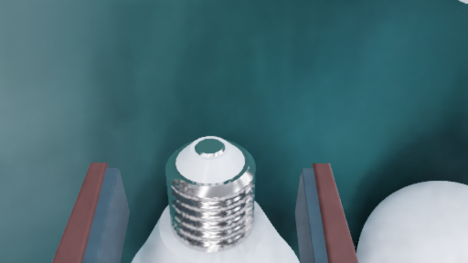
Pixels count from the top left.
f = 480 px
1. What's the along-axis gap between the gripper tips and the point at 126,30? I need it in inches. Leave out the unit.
1.3
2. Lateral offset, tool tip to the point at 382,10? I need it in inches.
right 2.1
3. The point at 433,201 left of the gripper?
no
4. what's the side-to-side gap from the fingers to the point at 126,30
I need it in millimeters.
left 24
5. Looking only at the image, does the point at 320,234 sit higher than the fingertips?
no
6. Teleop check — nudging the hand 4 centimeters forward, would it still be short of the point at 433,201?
no
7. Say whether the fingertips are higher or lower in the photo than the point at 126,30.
lower
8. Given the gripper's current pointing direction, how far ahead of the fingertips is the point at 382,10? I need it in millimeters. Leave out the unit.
55
